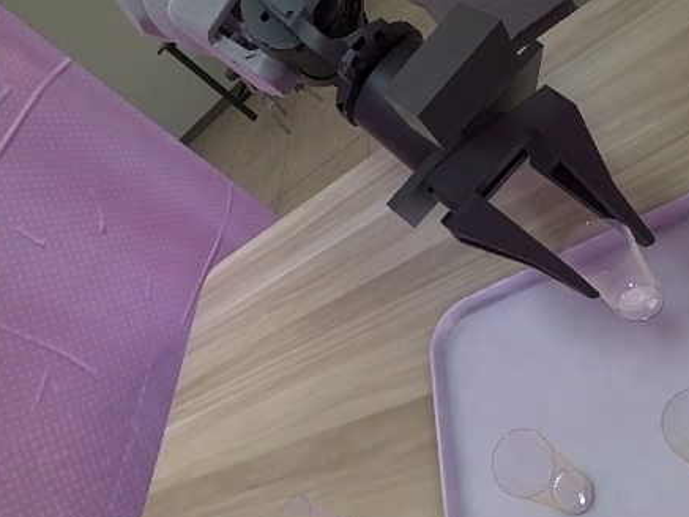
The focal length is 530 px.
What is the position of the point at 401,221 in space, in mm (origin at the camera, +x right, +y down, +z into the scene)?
(57, -38, 534)

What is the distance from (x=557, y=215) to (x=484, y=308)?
0.291 ft

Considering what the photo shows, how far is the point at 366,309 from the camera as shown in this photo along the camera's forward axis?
19.71 inches

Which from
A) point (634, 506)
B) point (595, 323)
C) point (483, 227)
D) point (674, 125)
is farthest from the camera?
point (674, 125)

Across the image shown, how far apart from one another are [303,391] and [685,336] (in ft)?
1.050

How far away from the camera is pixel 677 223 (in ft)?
1.074

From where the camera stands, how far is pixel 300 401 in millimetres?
500

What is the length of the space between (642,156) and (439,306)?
18.3cm

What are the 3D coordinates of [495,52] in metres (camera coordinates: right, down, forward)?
(0.053, -0.072, 0.185)

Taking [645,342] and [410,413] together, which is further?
[410,413]

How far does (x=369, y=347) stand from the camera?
47.0cm

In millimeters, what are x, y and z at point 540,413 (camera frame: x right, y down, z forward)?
(120, 95, 327)

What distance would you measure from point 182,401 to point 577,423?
0.500 meters

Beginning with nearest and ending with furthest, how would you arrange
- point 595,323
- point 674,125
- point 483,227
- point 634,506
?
point 483,227 → point 634,506 → point 595,323 → point 674,125

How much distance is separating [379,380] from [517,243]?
22.9cm

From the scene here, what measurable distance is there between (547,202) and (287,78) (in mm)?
227

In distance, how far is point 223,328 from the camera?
688 millimetres

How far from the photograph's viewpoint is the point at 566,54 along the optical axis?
487 millimetres

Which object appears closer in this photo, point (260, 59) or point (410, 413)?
point (260, 59)

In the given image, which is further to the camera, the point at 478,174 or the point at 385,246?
the point at 385,246

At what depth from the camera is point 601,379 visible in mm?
312

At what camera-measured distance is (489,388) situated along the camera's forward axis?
1.184 ft

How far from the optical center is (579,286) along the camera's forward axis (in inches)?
9.83
